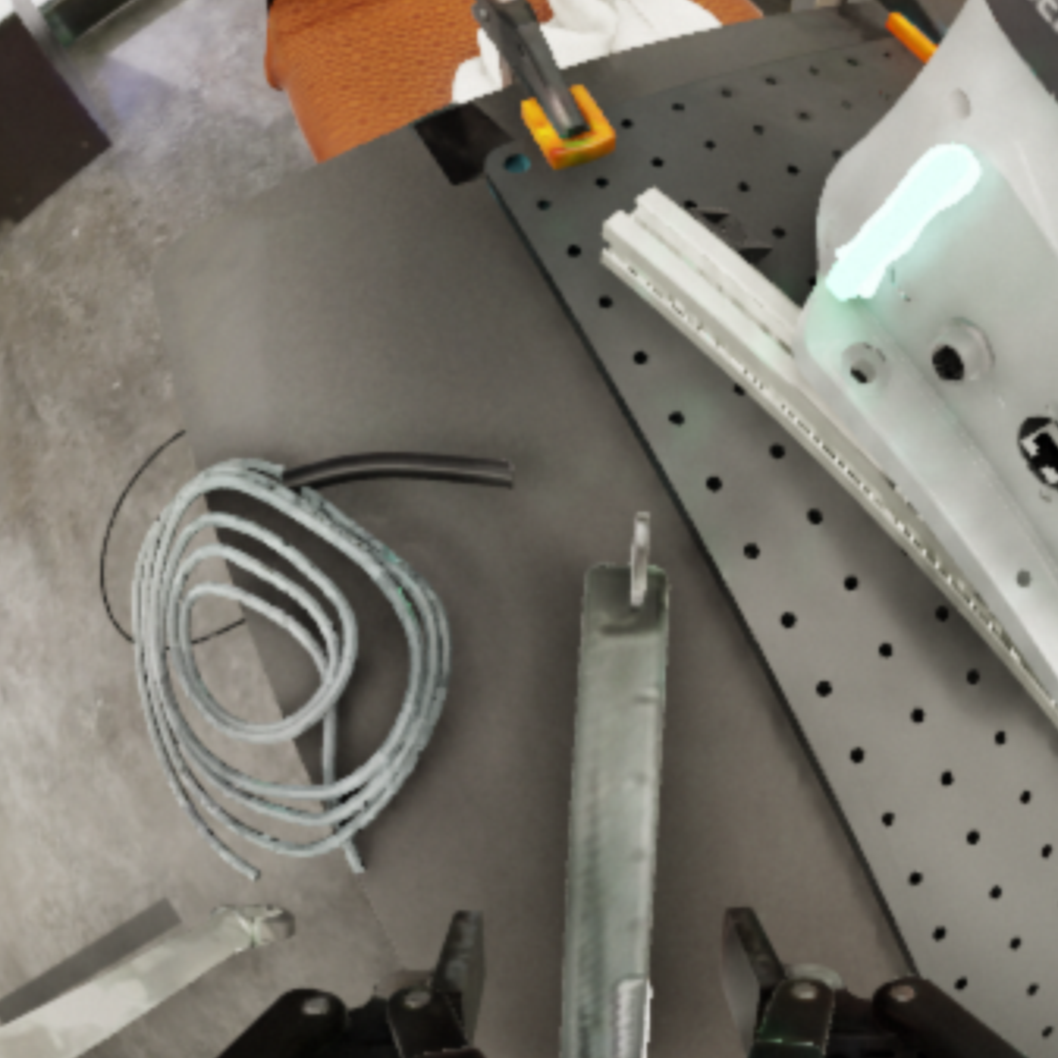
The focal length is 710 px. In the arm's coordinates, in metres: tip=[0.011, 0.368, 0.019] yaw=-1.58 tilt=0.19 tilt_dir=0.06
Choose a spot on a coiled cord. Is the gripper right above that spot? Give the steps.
Coiled cord: at (428, 676)
Where the gripper would land: (600, 911)
Gap right in the picture ~ -0.052 m
Gap up in the picture ~ 0.066 m
Picture right, in the arm's axes = (cos(yaw), sin(yaw)) = (cos(-1.58), sin(-1.58)) = (-0.009, -1.000)
Picture up, in the arm's axes = (-sin(yaw), cos(yaw)) = (1.000, -0.009)
Move = gap right * picture right + gap up * picture up = -0.052 * (-0.009, -1.000) + 0.066 * (1.000, -0.009) = (0.066, 0.051) m
Target = tip + move = (0.011, 0.368) + (0.066, 0.051) = (0.077, 0.419) m
Distance to move = sqrt(0.066**2 + 0.051**2) = 0.083 m
Lined up (within 0.02 m)? 0.083 >= 0.02, so no
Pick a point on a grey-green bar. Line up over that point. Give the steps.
Grey-green bar: at (638, 689)
Where the gripper would land: (600, 911)
Gap right in the picture ~ 0.010 m
Gap up in the picture ~ 0.063 m
Picture right, in the arm's axes = (cos(yaw), sin(yaw)) = (cos(-1.58), sin(-1.58)) = (-0.009, -1.000)
Picture up, in the arm's axes = (-sin(yaw), cos(yaw)) = (1.000, -0.009)
Move = gap right * picture right + gap up * picture up = 0.010 * (-0.009, -1.000) + 0.063 * (1.000, -0.009) = (0.063, -0.011) m
Target = tip + move = (0.011, 0.368) + (0.063, -0.011) = (0.074, 0.357) m
Distance to move = sqrt(0.063**2 + (-0.011)**2) = 0.064 m
Lined up before the move (within 0.02 m)? 0.064 >= 0.02, so no
